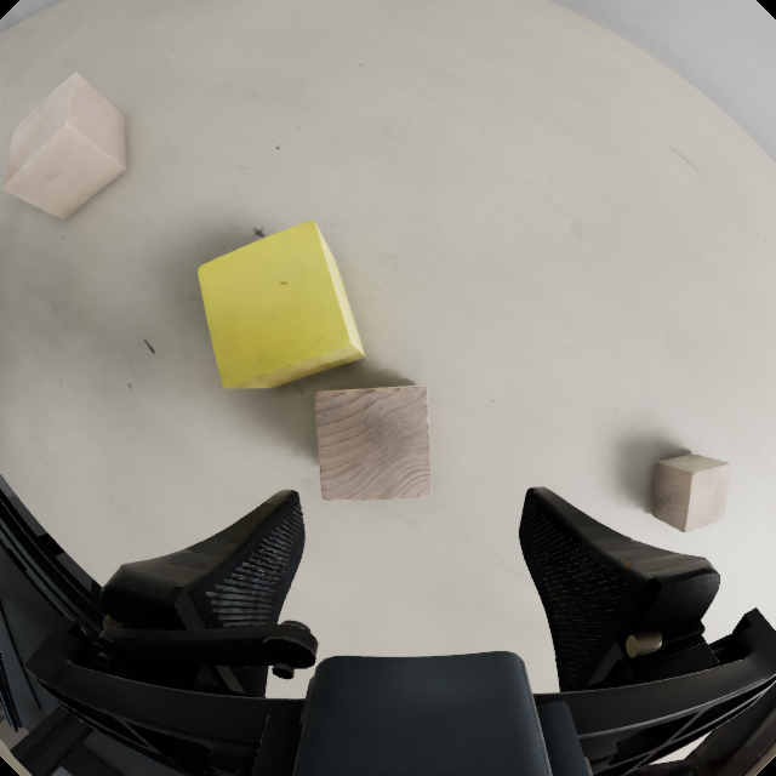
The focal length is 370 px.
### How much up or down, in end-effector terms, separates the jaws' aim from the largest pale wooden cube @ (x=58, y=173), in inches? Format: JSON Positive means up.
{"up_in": 7.4}

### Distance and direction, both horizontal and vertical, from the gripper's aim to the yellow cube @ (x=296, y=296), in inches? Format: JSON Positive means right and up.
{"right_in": -1.9, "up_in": 2.7}

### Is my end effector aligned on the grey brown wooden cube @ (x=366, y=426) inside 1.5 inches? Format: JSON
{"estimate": true}

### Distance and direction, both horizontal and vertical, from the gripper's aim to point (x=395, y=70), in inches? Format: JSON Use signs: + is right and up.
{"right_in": -0.3, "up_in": 9.7}

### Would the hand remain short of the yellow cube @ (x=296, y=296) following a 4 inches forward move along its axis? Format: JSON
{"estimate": false}

